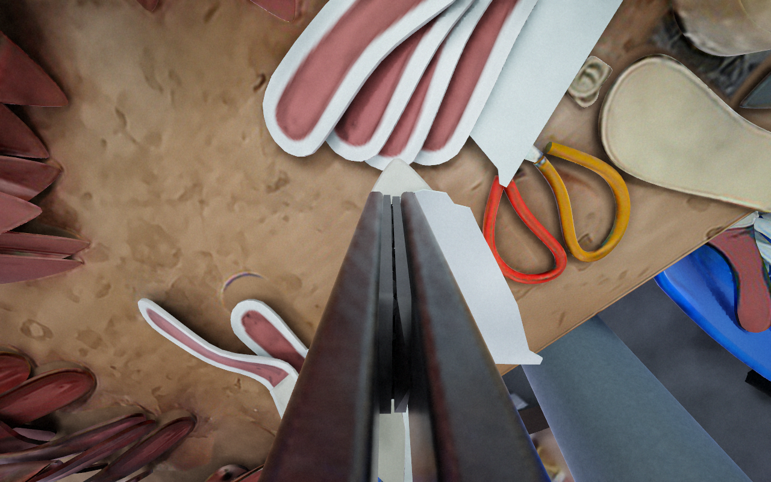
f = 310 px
Determine whether the gripper is lined up with the insole at 337,73 to a tolerance of 40 millimeters. Write 1 for yes and 0 for no.
Answer: 0
Fingertips: closer than 100 millimeters to pixel 273,325? Write 1 for yes and 0 for no.
Answer: 0
Whether the cream insole at 686,131 is to the gripper's right. Write 1 for yes and 0 for no.
Answer: 1
Align with pixel 682,67: left or right?
Answer: Confirmed: right.
